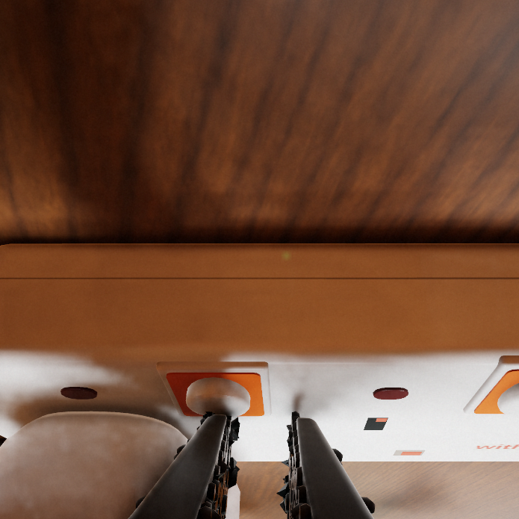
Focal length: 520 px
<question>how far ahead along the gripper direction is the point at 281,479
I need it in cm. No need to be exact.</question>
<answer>11</answer>
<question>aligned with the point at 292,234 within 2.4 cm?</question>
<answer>No.</answer>
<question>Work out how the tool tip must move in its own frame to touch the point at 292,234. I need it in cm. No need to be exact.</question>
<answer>right 1, up 4, forward 1</answer>
